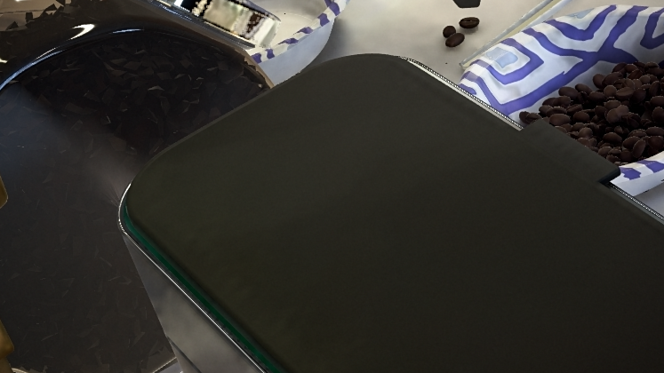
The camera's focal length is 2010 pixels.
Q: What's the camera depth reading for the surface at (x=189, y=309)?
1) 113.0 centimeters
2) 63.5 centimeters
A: 2)
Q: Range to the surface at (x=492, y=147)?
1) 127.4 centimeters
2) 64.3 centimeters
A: 2)
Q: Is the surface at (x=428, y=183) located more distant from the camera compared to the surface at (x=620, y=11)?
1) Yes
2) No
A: 2)
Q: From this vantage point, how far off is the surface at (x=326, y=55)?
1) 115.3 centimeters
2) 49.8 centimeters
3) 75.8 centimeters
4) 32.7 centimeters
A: 1)
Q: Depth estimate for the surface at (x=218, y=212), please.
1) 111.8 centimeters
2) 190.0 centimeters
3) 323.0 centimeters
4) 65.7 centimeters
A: 4)
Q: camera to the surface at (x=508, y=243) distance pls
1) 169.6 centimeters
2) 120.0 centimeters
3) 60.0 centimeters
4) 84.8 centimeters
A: 3)
